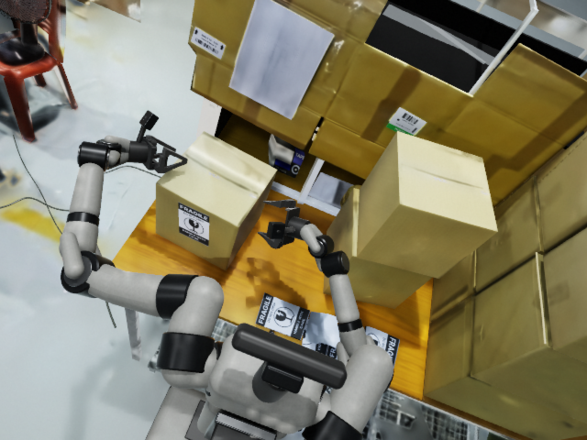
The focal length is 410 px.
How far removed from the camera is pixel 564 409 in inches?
40.66

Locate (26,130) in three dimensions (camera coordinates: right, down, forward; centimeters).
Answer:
(-152.6, -51.0, 236.0)

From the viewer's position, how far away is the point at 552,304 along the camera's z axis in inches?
34.32

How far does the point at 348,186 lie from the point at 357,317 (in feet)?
2.300

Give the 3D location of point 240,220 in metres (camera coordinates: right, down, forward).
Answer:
(-0.142, 0.001, 1.113)

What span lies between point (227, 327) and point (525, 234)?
54.99 inches

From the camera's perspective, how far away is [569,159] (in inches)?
40.68

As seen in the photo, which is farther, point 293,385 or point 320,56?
point 320,56

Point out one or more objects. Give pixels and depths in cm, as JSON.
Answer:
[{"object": "metal rack", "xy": [561, 25], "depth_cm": 125.9}, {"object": "brown cardboard box", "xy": [397, 225], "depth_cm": 101.1}]

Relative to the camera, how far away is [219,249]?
1.222 metres

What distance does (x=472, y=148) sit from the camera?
1.137 m

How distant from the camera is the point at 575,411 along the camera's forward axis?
1023 millimetres

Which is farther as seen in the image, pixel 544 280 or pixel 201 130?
pixel 201 130

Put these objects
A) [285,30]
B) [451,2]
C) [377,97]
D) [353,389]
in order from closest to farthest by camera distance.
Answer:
[353,389] → [285,30] → [377,97] → [451,2]

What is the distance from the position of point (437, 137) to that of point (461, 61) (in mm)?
252

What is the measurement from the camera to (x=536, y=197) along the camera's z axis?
1.102 metres

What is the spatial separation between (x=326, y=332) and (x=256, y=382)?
1.990ft

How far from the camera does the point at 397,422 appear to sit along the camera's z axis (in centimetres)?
197.5
